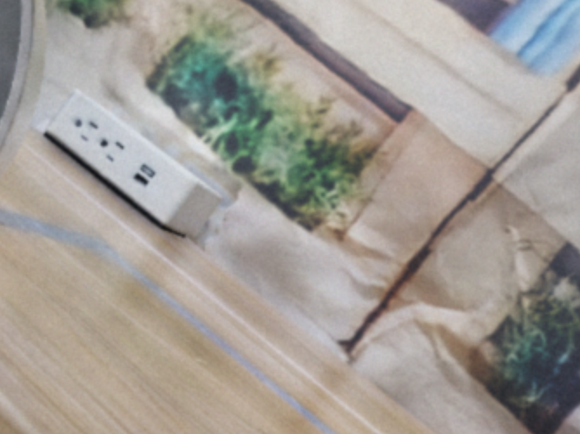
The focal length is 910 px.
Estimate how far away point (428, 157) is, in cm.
70.2
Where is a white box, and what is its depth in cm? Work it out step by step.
Location: (96, 134)
Endpoints: (57, 111), (204, 222)
Size in the image = √((204 − 57)² + (222 − 111)²) = 184 px
Real size ≈ 15.3 cm
Depth = focal length × real size ÷ size in the image = 910 × 15.3 ÷ 184 = 75.7 cm
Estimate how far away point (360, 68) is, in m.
0.74
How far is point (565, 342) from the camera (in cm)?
65.7
